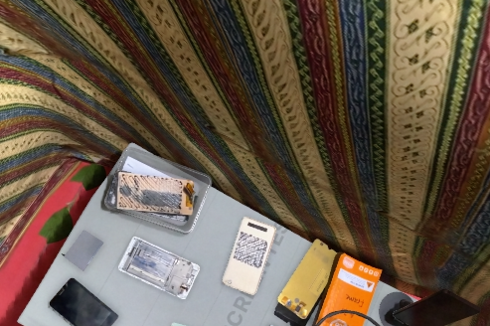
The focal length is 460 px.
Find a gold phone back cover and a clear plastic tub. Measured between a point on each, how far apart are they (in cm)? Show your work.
Gold phone back cover: pixel (253, 255), depth ~ 88.5 cm
Clear plastic tub: pixel (185, 174), depth ~ 87.0 cm
Difference across the image ~ 20.1 cm
Depth difference = 88.5 - 87.0 = 1.5 cm
Straight-line distance = sqrt(difference across the image**2 + depth difference**2) = sqrt(20.1**2 + 1.5**2) = 20.2 cm
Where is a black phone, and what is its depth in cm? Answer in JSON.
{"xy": [80, 307], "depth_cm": 80.5}
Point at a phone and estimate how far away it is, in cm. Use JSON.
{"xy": [442, 306], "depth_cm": 77.9}
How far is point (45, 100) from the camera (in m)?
0.736
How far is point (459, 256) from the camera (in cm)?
66.7
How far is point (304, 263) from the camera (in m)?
0.897
